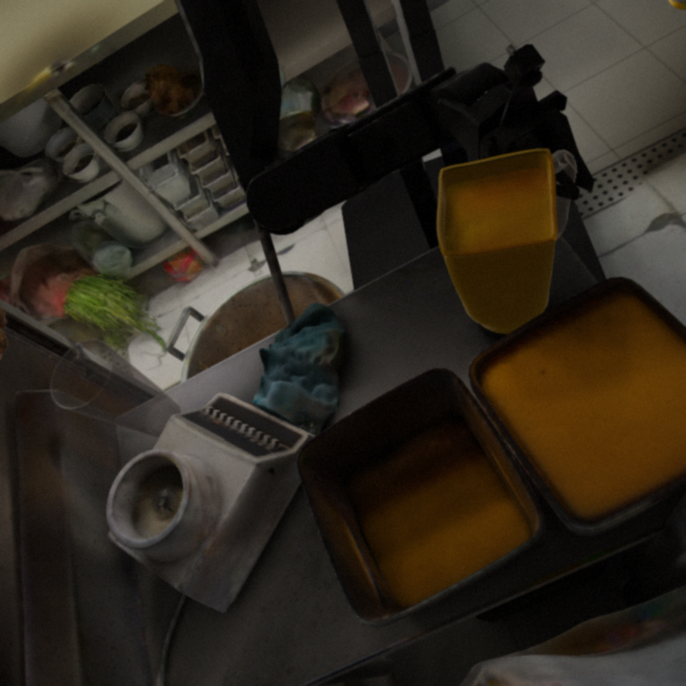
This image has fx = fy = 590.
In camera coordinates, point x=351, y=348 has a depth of 31.3 inches.
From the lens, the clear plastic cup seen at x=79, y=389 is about 30.0 inches away.
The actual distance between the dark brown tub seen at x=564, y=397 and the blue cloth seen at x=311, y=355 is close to 12.7 inches.
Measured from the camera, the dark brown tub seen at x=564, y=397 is 22.1 inches away.
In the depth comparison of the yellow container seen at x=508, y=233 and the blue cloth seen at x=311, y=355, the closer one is the yellow container.
